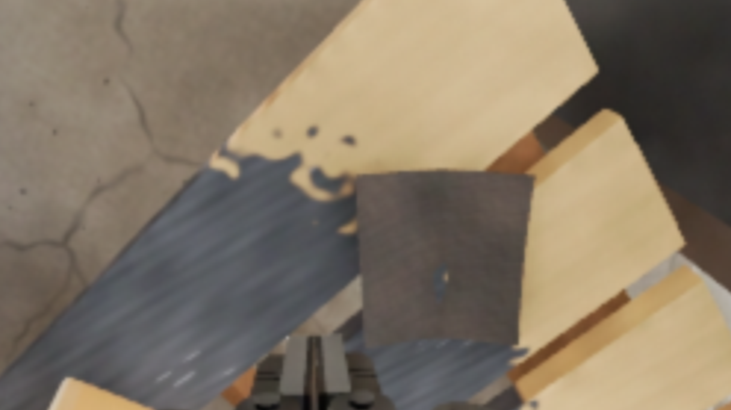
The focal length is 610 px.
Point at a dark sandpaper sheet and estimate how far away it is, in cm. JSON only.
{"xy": [487, 263], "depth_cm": 29.5}
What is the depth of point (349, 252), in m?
0.291
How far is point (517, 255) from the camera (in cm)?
29.0
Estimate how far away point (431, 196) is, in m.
0.278
